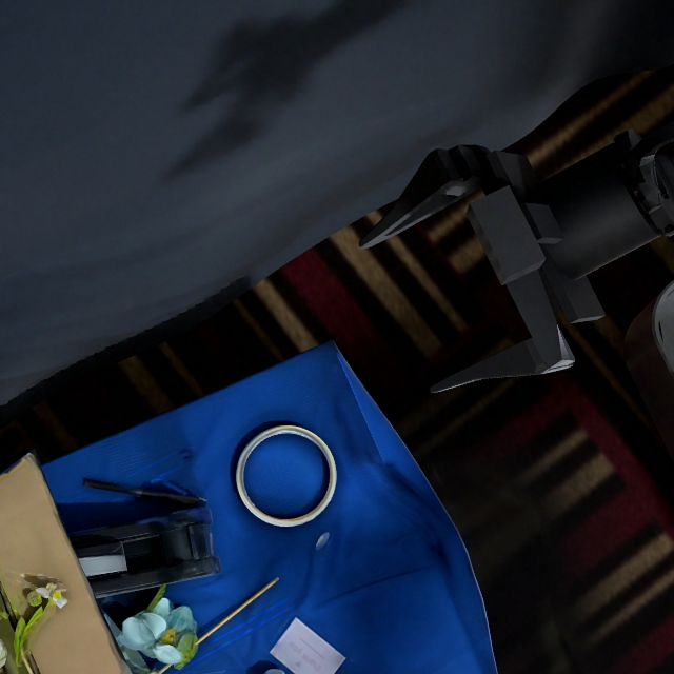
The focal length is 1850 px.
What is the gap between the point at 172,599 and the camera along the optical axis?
1.662 m

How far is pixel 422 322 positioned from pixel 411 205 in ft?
3.168

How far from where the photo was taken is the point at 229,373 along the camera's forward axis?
77.96 inches

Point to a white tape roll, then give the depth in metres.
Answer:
(323, 449), 1.664 metres

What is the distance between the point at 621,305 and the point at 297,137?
0.572 metres

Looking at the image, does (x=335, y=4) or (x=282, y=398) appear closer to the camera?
(x=335, y=4)

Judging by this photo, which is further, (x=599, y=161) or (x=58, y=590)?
(x=58, y=590)

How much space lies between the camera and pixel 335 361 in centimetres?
169.0

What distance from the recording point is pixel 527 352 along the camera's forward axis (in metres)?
0.996

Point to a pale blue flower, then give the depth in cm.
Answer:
(156, 631), 162.0 cm

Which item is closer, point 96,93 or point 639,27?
point 96,93

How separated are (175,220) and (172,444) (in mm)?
238

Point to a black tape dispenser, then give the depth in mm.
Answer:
(159, 554), 1653 mm

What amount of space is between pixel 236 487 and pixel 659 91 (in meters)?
0.692

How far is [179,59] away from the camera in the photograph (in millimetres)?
1192

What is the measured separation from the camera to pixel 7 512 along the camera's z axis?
5.110 ft

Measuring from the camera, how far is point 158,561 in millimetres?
1653

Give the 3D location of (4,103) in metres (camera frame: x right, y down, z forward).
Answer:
(-0.197, -0.138, 1.096)

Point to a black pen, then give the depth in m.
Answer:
[113, 489], 1.669 m

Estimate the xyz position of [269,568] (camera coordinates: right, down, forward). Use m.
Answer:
(-0.061, 0.208, 1.665)

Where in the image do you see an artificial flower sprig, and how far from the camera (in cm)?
(54, 595), 151.9 cm

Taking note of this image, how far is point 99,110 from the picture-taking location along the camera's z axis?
1.193m
